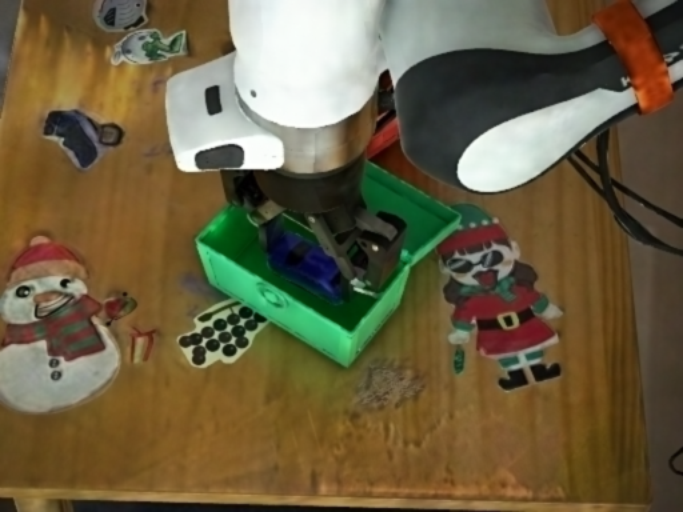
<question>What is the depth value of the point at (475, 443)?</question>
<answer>From where the picture was taken, the point at (475, 443) is about 1053 millimeters away.</answer>
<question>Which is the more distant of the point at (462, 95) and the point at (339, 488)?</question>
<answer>Comparing the point at (339, 488) and the point at (462, 95), the more distant object is the point at (339, 488).</answer>
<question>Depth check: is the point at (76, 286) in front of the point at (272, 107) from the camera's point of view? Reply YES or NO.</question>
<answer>NO.</answer>
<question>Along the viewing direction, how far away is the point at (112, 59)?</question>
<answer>In this image, the depth of the point at (112, 59) is roughly 1241 millimeters.</answer>
